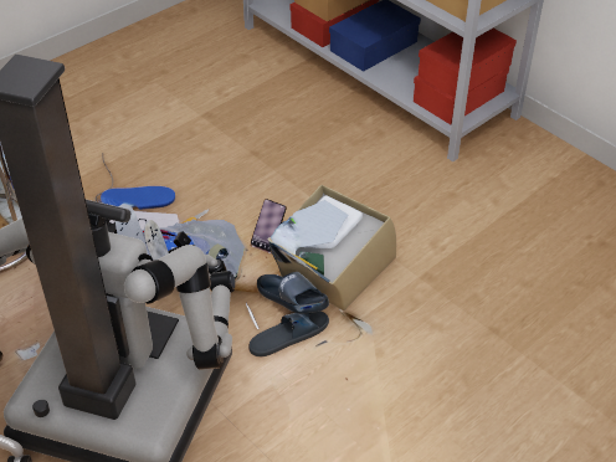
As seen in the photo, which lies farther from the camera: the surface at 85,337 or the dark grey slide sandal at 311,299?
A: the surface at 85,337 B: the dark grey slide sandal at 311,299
B
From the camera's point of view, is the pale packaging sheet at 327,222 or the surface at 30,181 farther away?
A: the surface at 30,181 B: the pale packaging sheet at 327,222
B
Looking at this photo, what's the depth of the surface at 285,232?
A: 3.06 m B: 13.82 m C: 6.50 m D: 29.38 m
A
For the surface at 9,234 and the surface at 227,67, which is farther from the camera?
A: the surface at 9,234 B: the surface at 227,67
B
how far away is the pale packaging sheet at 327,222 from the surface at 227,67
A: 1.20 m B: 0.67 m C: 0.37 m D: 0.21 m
A
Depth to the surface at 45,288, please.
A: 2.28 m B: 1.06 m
A
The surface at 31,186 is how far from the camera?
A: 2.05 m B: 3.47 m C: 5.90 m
A
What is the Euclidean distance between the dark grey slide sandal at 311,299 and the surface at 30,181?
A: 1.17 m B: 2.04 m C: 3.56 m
A
